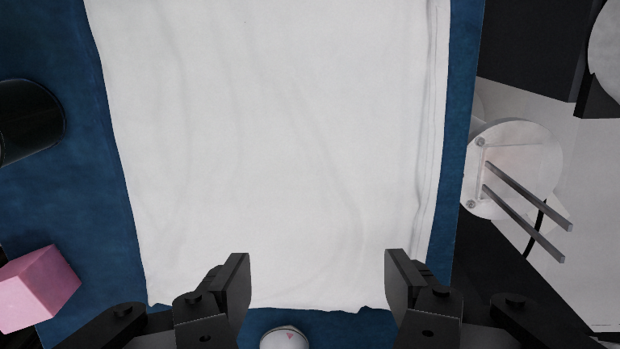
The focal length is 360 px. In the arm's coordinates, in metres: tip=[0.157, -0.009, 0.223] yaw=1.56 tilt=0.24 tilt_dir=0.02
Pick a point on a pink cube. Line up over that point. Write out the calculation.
Pink cube: at (27, 278)
Going straight down, the gripper lands at: (313, 118)
Gap right in the picture ~ -0.343 m
Gap up in the picture ~ -0.169 m
Picture right, in the arm's axes = (cos(yaw), sin(yaw)) = (cos(1.56), sin(1.56)) = (0.011, 1.000)
Picture up, in the arm's axes = (-sin(yaw), cos(yaw)) = (-1.000, 0.011)
Move = gap right * picture right + gap up * picture up = -0.343 * (0.011, 1.000) + (-0.169) * (-1.000, 0.011) = (0.165, -0.345) m
Target = tip + move = (0.157, -0.009) + (0.165, -0.345) = (0.322, -0.354) m
Length of the move = sqrt(0.165**2 + (-0.345)**2) = 0.382 m
Lined up before the move (within 0.02 m)? 0.382 >= 0.02, so no
